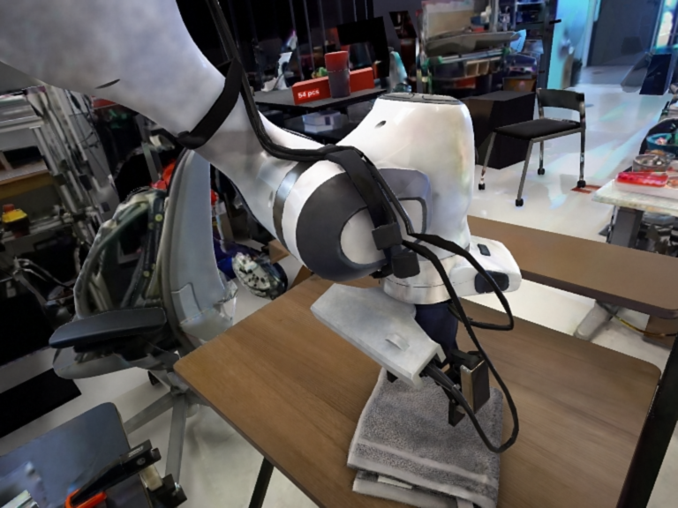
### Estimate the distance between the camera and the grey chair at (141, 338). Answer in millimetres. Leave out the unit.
1083

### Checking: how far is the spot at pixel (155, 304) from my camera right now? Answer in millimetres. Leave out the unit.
1159

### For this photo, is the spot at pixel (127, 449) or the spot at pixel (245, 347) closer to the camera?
spot at pixel (127, 449)

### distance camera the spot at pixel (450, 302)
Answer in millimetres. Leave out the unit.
403

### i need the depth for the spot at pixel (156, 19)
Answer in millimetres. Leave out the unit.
220

